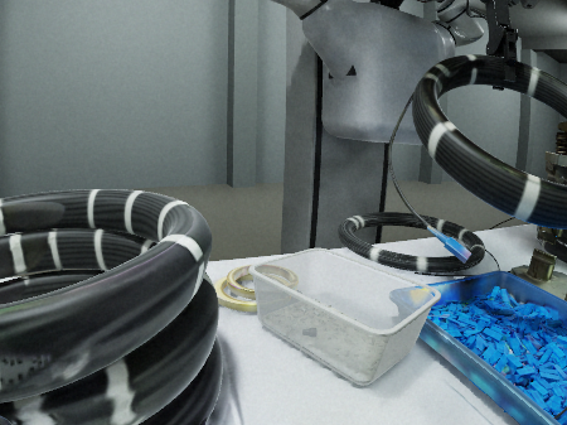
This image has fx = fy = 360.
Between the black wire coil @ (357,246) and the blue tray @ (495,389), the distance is 37.5 cm.
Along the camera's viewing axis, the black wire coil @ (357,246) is 61.0 cm out.
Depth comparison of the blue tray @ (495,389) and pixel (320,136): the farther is pixel (320,136).
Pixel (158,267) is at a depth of 17.9 cm.
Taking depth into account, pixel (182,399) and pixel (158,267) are 9.6 cm apart.
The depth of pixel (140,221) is 33.7 cm.
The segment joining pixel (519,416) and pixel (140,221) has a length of 39.4 cm.
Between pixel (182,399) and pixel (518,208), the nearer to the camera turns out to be pixel (182,399).
